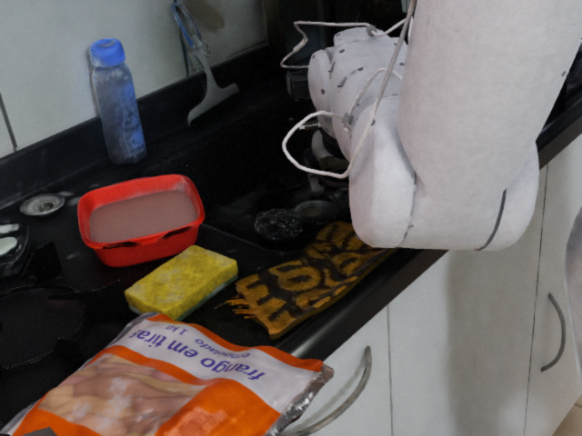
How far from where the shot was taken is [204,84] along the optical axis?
121.2cm

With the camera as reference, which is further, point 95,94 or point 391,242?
point 95,94

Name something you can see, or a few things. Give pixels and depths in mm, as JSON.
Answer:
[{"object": "yellow sponge", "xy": [197, 274], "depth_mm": 777}, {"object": "bottle", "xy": [125, 120], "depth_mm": 1038}]

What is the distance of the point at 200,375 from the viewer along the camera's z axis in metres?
0.613

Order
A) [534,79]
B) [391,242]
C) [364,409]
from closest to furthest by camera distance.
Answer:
[534,79] → [391,242] → [364,409]

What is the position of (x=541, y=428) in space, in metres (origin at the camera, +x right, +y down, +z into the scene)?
(0.454, 0.381, 1.376)

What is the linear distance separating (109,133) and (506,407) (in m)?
0.737

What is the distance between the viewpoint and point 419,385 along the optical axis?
921 mm

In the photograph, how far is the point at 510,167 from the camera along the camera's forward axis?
0.450 m

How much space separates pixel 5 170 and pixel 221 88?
0.362 m

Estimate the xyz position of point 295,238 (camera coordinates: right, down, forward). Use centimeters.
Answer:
(0.6, 2.8, 103.5)

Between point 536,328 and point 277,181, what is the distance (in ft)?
1.550

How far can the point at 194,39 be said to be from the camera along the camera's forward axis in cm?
114.6

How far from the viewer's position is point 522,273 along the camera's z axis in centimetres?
108.6

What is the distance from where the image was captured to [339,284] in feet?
2.465

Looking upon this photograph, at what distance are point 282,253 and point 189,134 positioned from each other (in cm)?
37.8

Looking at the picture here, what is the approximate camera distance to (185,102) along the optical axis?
3.905 ft

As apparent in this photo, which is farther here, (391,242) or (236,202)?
(236,202)
